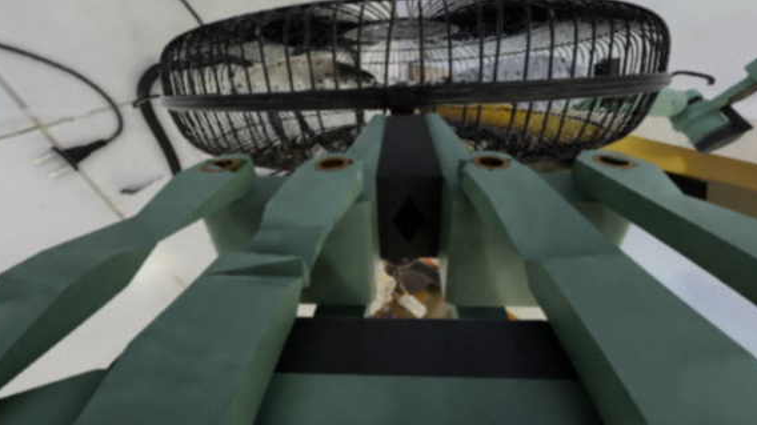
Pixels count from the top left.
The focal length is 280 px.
Query: Left or right: where is the black power cord at (77, 152) relative to the jaws?
Result: Left
Query: Left or right: where is the black fan at (513, 143) relative to the jaws?
Result: Right
Query: Left or right: where is point (656, 83) relative to the jaws?
Result: Right
Query: Left or right: where is point (601, 88) relative to the jaws?
Result: Right
Query: Along the gripper's pointing direction, would point (601, 88) lie beyond a 4 centimeters advance? Return a boolean.
Result: False
Query: How far does the TCP still need to travel forward to reach the level of the black power cord at (77, 152)? (in cm)
Result: 19.5 centimeters
